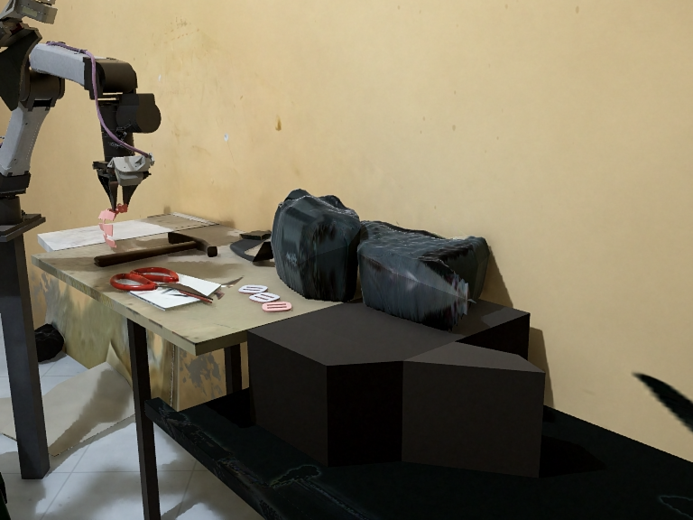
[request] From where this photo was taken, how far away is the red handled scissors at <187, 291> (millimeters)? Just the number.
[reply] 1152
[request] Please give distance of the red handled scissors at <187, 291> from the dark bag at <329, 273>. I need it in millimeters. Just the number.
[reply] 231
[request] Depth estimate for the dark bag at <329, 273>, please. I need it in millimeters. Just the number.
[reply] 1113
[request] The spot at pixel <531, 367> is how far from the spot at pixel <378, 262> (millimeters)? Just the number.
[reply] 279
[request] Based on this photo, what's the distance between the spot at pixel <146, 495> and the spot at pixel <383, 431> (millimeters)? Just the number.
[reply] 888
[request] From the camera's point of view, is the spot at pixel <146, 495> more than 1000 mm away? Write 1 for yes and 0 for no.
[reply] 1
